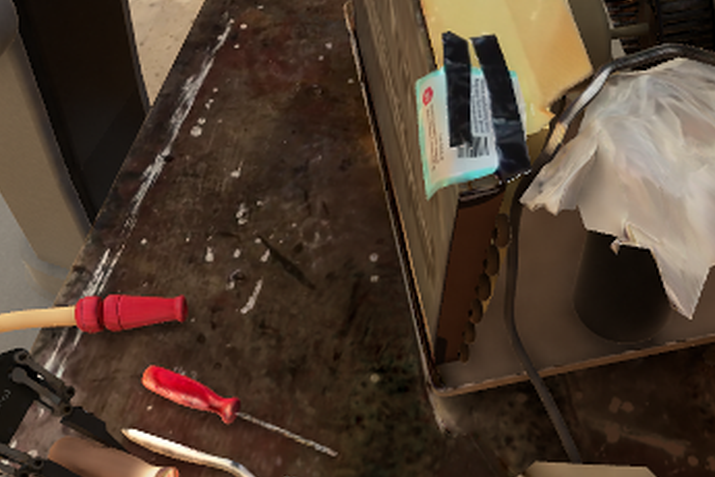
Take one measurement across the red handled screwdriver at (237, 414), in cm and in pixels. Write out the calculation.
Physical span ~ 18.2 cm
Edges: (144, 373), (332, 456)
Span in the image = sqrt((332 - 144)**2 + (456 - 373)**2) = 206 px
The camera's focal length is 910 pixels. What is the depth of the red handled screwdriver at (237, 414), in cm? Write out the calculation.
Depth = focal length * physical span / span in the image = 910 * 18.2 / 206 = 80.4 cm
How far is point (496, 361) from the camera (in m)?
0.789
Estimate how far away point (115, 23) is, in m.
1.053
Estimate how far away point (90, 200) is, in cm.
118.0
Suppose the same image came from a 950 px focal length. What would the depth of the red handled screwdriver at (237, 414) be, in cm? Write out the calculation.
Depth = focal length * physical span / span in the image = 950 * 18.2 / 206 = 83.9 cm
